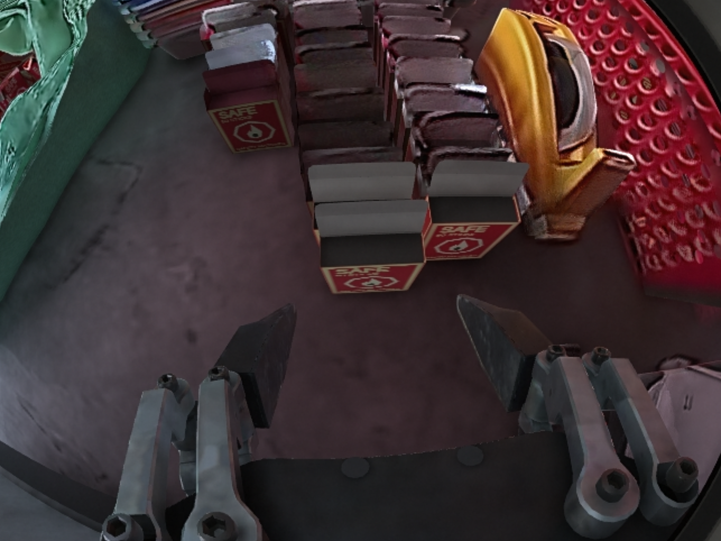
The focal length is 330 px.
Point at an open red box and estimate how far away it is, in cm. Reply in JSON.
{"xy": [370, 263], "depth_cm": 17.9}
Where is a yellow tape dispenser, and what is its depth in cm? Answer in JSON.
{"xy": [543, 62], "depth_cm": 17.5}
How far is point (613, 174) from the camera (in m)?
0.156
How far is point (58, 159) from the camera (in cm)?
25.1
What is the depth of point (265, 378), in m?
0.086
